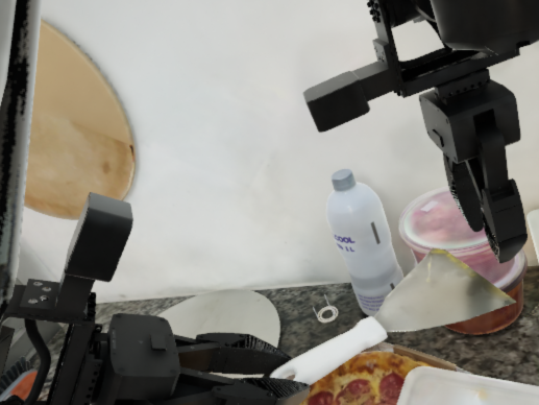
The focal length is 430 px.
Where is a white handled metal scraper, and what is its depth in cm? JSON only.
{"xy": [451, 285], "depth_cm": 44.7}
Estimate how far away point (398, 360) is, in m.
0.565
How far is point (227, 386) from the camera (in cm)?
33.5
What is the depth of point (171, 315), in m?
0.870
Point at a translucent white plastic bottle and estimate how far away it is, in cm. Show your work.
Location: (362, 249)
Edges: (343, 257), (390, 241)
Size in the image = √((390 − 343)² + (257 − 241)²) = 50 px
Real size ≈ 7.2 cm
Distance = focal length × real size / size in the image = 430 × 7.2 / 50 = 61.9 cm
